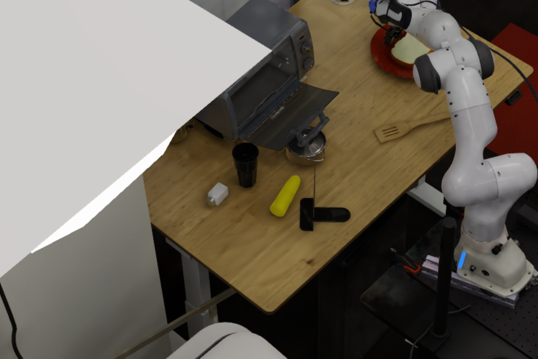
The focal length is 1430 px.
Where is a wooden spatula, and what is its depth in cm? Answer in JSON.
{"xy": [400, 131], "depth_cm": 425.8}
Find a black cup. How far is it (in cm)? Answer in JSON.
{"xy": [242, 164], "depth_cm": 405.5}
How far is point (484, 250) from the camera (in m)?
3.86
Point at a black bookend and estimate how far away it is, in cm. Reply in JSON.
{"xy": [333, 213], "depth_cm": 407.3}
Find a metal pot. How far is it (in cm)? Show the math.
Location: (302, 160)
Edges: (287, 156), (324, 157)
Size in the image = √((324 − 287)² + (157 − 156)²) = 37 px
Actual size ≈ 10.9 cm
Distance = focal length × actual size ÷ size in the image = 1430 × 10.9 ÷ 37 = 421.3 cm
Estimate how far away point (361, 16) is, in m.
4.60
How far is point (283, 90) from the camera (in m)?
4.29
